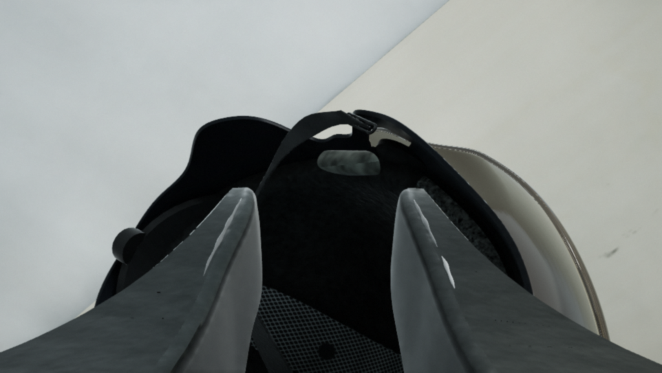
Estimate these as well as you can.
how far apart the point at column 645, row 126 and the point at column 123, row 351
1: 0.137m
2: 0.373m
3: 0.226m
2
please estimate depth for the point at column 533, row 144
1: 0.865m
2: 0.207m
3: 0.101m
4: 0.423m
4
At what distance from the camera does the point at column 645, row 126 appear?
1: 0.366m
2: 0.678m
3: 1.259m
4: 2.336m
1
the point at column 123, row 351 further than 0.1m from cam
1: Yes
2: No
2
